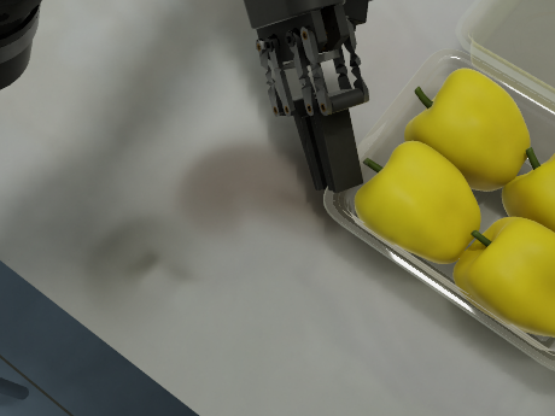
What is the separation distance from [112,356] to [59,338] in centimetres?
10.3

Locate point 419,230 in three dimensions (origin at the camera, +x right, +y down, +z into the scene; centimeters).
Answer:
(9.4, 1.5, 48.0)

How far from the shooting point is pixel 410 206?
475 mm

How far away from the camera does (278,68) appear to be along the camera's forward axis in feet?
1.656

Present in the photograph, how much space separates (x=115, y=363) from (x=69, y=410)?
10.4 cm

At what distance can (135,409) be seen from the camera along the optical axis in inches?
49.15

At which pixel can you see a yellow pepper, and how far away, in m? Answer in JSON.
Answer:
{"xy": [520, 271], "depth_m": 0.453}

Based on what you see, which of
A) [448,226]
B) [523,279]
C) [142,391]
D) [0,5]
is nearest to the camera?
[0,5]

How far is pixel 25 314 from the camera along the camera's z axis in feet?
4.351

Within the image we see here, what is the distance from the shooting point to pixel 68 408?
4.129 feet

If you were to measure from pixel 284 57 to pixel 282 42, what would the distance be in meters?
0.011

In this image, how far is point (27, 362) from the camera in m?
1.293

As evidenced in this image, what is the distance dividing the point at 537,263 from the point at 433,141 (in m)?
0.110

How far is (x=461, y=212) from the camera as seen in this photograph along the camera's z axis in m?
0.493

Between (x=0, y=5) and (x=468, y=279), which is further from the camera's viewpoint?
(x=468, y=279)

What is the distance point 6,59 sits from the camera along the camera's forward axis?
1.159 ft

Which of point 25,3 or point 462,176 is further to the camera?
point 462,176

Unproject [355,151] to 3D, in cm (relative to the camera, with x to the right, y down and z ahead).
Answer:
(5.4, -3.9, 49.9)
